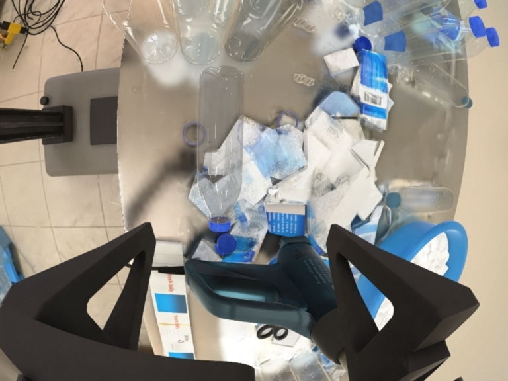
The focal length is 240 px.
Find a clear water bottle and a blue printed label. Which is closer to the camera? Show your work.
Clear water bottle: pixel (222, 92), depth ≈ 25.0 cm
Blue printed label: pixel (374, 100), depth ≈ 34.4 cm
Comparison: 25.0 < 34.4
Closer to the camera: clear water bottle
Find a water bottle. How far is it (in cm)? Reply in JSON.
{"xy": [395, 46], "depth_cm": 27.9}
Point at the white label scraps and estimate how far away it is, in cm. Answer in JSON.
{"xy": [321, 185], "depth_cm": 35.4}
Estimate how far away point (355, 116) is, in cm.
34.4
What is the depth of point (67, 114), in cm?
75.0
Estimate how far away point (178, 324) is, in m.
0.368
